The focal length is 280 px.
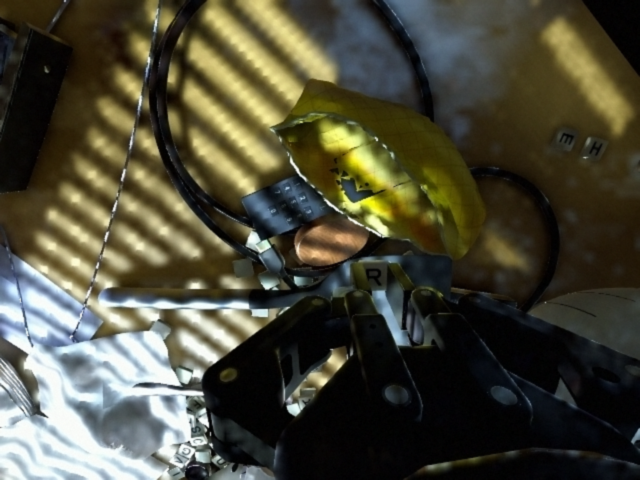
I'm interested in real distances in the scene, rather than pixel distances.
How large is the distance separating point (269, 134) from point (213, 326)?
21.3cm

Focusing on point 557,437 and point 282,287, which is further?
point 282,287

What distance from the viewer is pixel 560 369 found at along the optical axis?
3.51 inches

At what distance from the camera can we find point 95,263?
0.959ft

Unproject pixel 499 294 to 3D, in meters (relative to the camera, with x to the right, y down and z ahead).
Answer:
(0.196, 0.059, 0.308)

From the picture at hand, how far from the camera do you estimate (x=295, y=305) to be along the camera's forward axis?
0.379ft

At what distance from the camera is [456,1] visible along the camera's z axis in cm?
23.5

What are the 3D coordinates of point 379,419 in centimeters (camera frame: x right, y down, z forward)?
(1.4, 4.1, 6.5)

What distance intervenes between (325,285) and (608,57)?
1.065 feet

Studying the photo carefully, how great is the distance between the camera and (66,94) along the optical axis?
0.820 ft

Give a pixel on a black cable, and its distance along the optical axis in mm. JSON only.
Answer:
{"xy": [164, 144], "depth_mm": 257}

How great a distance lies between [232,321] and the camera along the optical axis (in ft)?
1.025

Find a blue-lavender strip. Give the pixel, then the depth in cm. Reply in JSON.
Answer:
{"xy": [49, 298], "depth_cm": 30.0}

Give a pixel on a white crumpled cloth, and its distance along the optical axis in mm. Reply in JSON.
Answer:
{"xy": [126, 431], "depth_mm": 326}

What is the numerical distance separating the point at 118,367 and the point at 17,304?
0.122 m

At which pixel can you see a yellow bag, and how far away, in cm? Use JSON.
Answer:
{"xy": [434, 186], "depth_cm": 23.8}

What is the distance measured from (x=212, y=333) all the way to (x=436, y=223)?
10.41 inches

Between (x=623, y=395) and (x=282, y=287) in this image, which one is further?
(x=282, y=287)

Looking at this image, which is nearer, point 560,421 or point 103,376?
point 560,421

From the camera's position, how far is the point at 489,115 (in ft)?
0.851

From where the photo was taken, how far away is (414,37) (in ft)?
0.793
